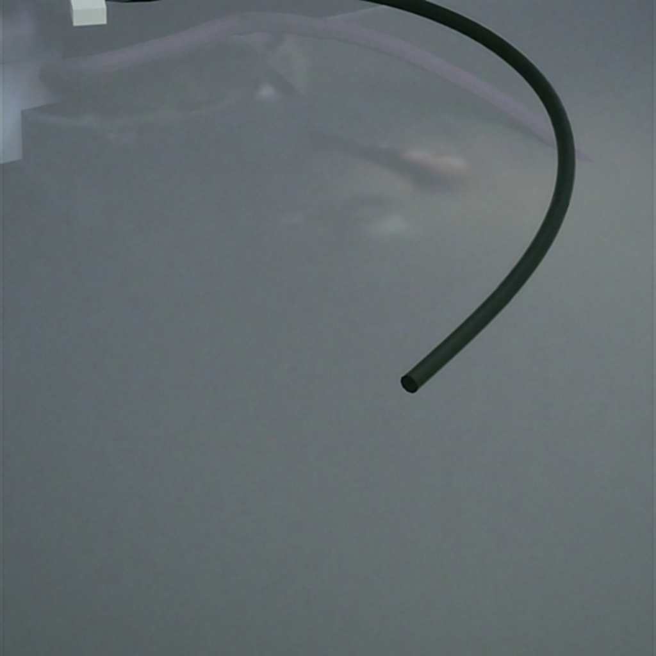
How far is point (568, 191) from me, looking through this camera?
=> In this image, the depth of point (568, 191) is roughly 24.7 inches.
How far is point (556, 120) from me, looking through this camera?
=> In this image, the depth of point (556, 120) is roughly 25.7 inches.
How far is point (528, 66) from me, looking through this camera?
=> In this image, the depth of point (528, 66) is roughly 26.5 inches.
